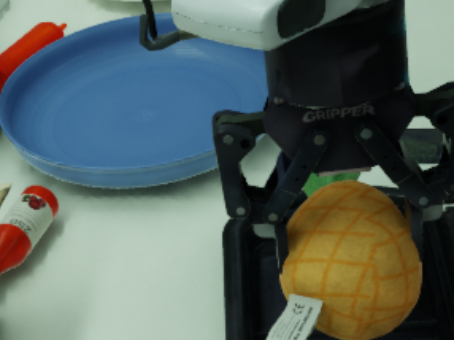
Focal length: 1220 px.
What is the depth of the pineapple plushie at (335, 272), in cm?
69.3
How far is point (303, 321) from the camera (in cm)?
69.7
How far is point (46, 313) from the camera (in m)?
0.88
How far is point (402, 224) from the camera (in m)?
0.71
